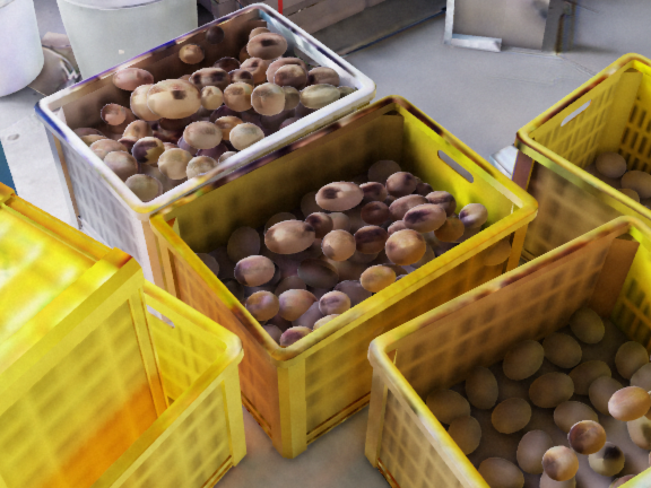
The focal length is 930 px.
<question>Is the round brown produce at pixel [415, 245] nearer to the point the photo was taken from than the point at [385, 139]?
A) Yes
B) No</question>
<answer>A) Yes</answer>
<question>How do the point at [166, 276] and the point at [110, 40] compare, which is closer to the camera?
A) the point at [166, 276]
B) the point at [110, 40]</question>
<answer>A) the point at [166, 276]</answer>
<question>When you look at this photo, can you tell me which of the two, the point at [608, 174] or the point at [326, 20], is positioned farther away from the camera that took it?
A) the point at [608, 174]
B) the point at [326, 20]</question>
<answer>B) the point at [326, 20]</answer>
<question>Please tell me the depth of the point at [46, 256] as seen from the camera.
A) 2.04 m
B) 1.09 m
C) 3.85 m
D) 7.24 m</question>
<answer>B) 1.09 m</answer>
<question>Please report the distance between the lens and the point at [74, 355].
A) 0.25 m
B) 2.17 m
C) 1.06 m
D) 0.52 m</question>
<answer>C) 1.06 m</answer>
